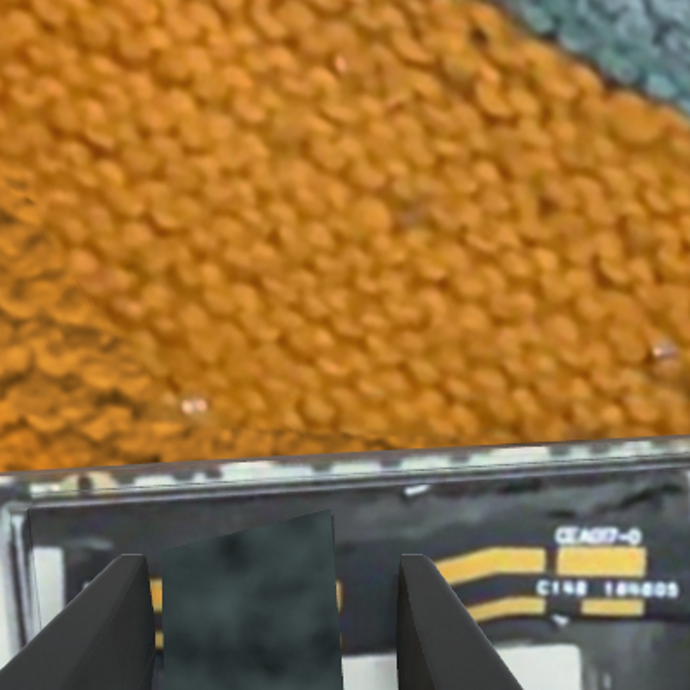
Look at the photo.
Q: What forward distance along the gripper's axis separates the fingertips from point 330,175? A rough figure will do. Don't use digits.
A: one inch
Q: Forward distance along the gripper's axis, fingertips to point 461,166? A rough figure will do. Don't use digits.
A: one inch
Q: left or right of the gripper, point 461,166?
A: right
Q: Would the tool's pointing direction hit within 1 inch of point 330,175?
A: no
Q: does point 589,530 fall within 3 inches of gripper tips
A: yes
